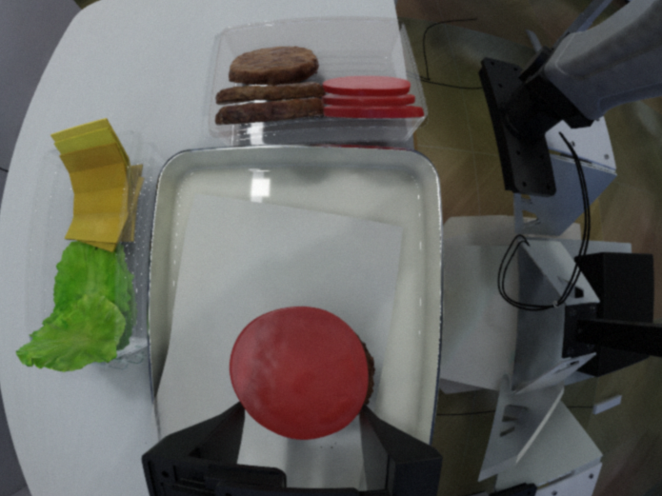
The clear box at (148, 196) lies at a distance from the green lettuce leaf at (65, 345) of about 15cm.
In the real scene, the brown patty at (246, 66) and the yellow cheese slice at (69, 145) are separated by 18cm, point to point.
The estimated depth of the yellow cheese slice at (69, 145) from the camera is 19cm.
In the comparison between the green lettuce leaf at (65, 345) and the brown patty at (246, 66), the closer to the camera is the green lettuce leaf.
Pixel (292, 458) lies at roughly 23cm from the camera.
